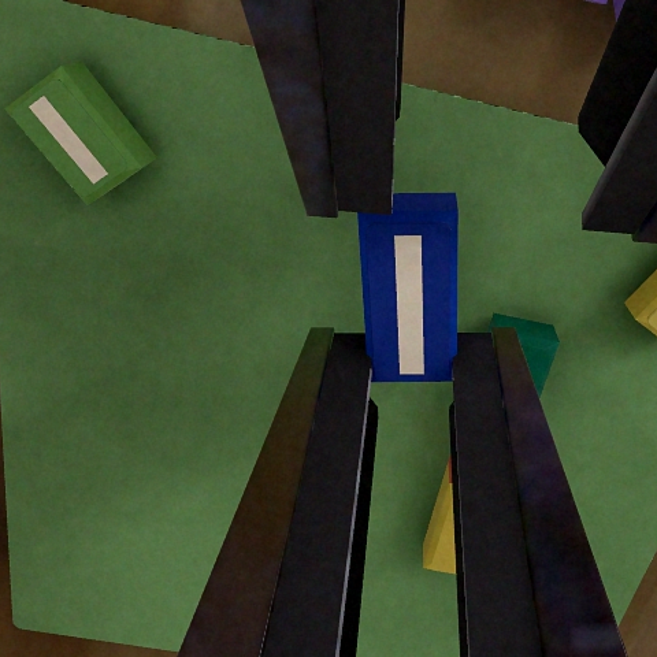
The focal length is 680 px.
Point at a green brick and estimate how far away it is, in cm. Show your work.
Pixel: (60, 103)
Edge pixels: (48, 159), (116, 105)
Apparent span = sqrt((116 - 48)^2 + (159 - 105)^2) = 87 px
True span ≈ 1.8 cm
Depth = focal length * true span / apparent span = 680 * 1.8 / 87 = 14.1 cm
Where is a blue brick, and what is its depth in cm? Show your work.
Pixel: (416, 345)
Edge pixels: (407, 193), (407, 381)
Apparent span = 381 - 193 = 188 px
True span ≈ 3.2 cm
Depth = focal length * true span / apparent span = 680 * 3.2 / 188 = 11.6 cm
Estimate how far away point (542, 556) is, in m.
0.08
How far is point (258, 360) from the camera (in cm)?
17.8
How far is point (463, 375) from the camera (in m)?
0.11
